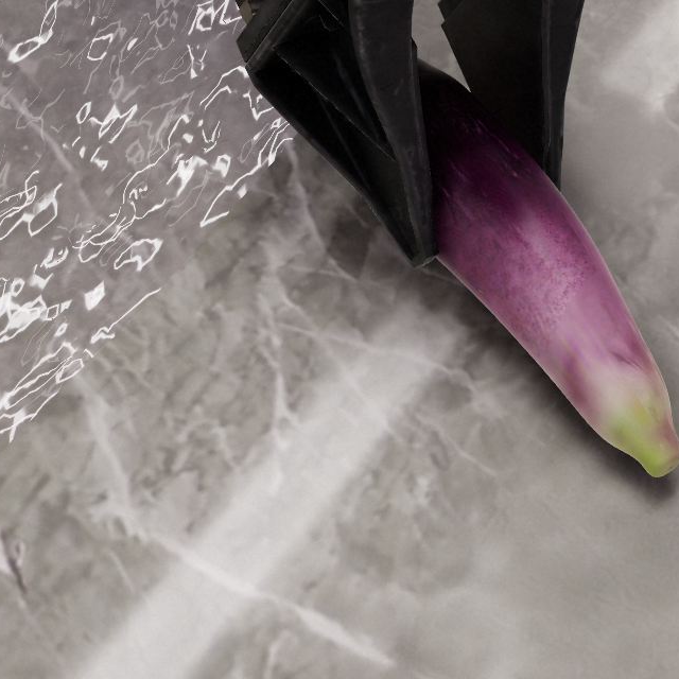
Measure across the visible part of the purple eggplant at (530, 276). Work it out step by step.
Actual size: about 3.8 cm
Opposite edges: (491, 312), (584, 228)
Size in the image = sqrt((584 - 491)^2 + (312 - 228)^2) = 125 px
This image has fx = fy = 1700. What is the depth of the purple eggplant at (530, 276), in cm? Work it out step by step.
Depth = focal length * actual size / size in the image = 1700 * 3.8 / 125 = 51.7 cm
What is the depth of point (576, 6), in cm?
50.2
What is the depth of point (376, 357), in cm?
53.0
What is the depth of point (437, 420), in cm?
51.6
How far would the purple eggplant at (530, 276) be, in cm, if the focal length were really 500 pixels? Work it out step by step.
Depth = focal length * actual size / size in the image = 500 * 3.8 / 125 = 15.2 cm
